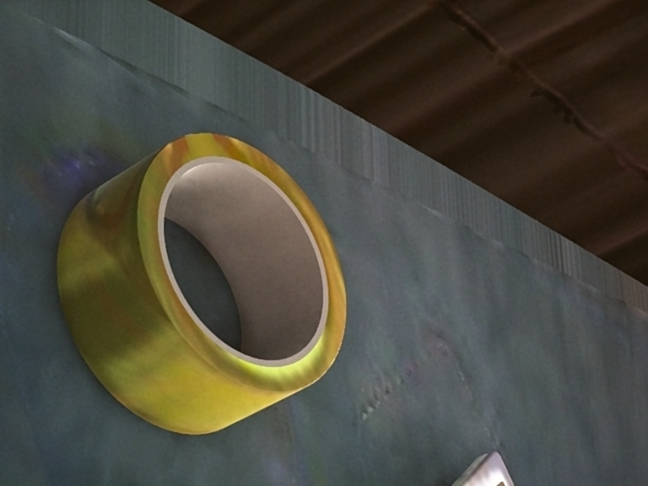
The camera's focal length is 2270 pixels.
Now determine: point (566, 440) or the yellow tape roll at (174, 347), which is farther from the camera?
point (566, 440)
I'm wondering how far the yellow tape roll at (174, 347) is from point (273, 259). Report lengths in cm.
10.4 centimetres
Tell me how far into the scene point (538, 435) sits, measured from the camera. Report lengths in cm.
115.1 centimetres
Depth to point (551, 437), please. Report lengths in cm.
115.8 centimetres
